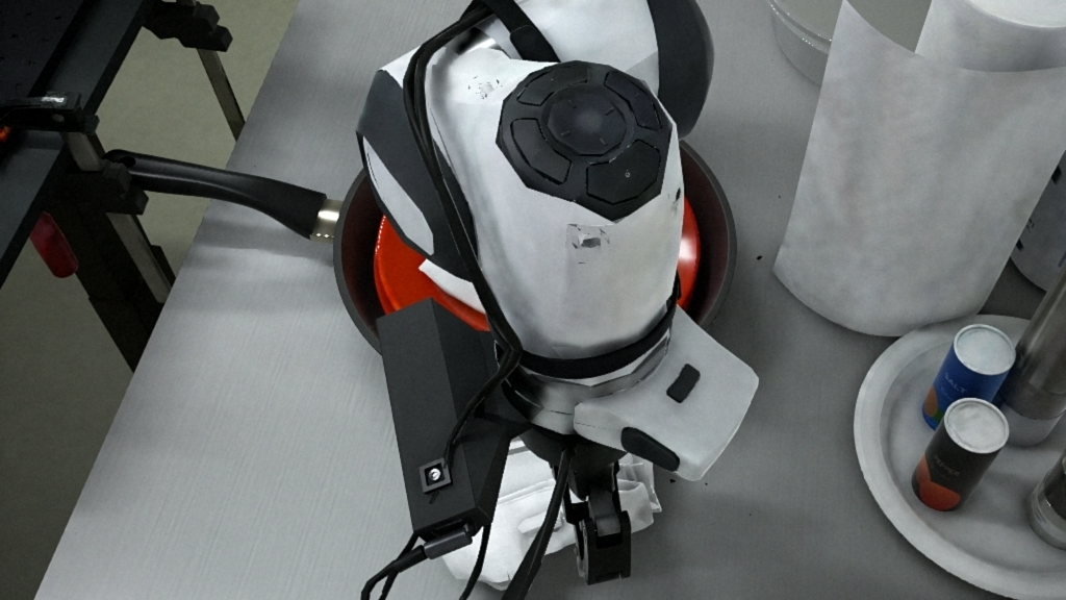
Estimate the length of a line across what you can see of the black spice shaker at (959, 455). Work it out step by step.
Real span ≈ 4.0 cm
Edge pixels: (932, 437), (985, 472)
Span in the image = √((985 - 932)² + (472 - 437)²) = 64 px
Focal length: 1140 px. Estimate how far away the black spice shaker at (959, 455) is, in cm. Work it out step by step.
Depth = focal length × real span / span in the image = 1140 × 4.0 / 64 = 71.2 cm
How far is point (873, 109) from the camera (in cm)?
72.7
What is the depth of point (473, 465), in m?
0.56
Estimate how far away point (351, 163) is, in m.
1.01
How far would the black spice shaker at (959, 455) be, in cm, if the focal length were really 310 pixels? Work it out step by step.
Depth = focal length × real span / span in the image = 310 × 4.0 / 64 = 19.4 cm
